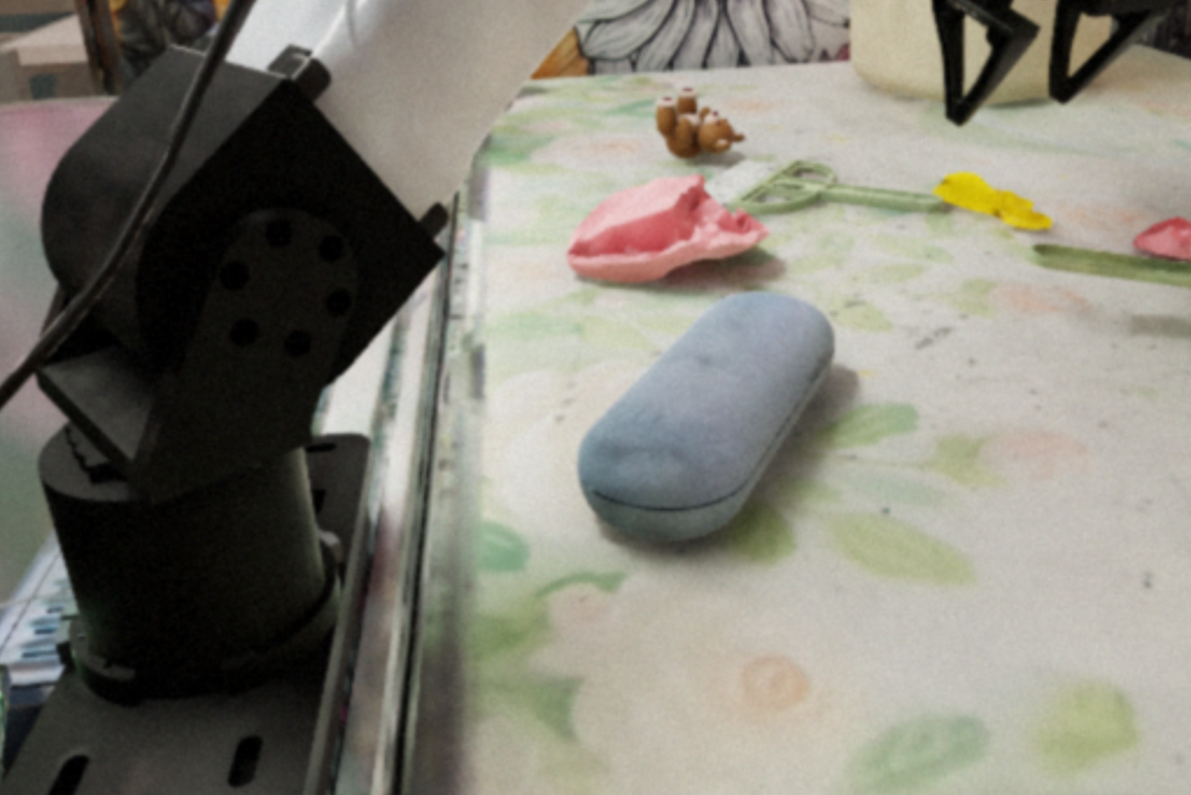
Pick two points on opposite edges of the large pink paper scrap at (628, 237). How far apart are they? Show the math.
Actual span ≈ 9.3 cm
Edge pixels: (566, 257), (724, 207)
Span in pixels = √((724 − 566)² + (257 − 207)²) = 166 px
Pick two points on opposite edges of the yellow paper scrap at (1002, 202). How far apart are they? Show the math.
Actual span ≈ 7.2 cm
Edge pixels: (942, 181), (1051, 219)
Span in pixels = √((1051 − 942)² + (219 − 181)²) = 115 px
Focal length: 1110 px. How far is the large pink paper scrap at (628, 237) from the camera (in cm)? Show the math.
Distance from the camera = focal length × actual span / span in pixels = 1110 × 9.3 / 166 = 62.2 cm
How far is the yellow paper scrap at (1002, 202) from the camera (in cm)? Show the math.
Distance from the camera = focal length × actual span / span in pixels = 1110 × 7.2 / 115 = 69.5 cm
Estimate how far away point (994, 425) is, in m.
0.44
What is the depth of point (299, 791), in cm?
24.8
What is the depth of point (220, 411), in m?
0.25
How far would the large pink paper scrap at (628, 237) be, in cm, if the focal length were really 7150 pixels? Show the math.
Distance from the camera = focal length × actual span / span in pixels = 7150 × 9.3 / 166 = 400.6 cm
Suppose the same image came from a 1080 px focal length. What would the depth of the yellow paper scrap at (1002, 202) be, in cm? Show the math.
Distance from the camera = focal length × actual span / span in pixels = 1080 × 7.2 / 115 = 67.6 cm
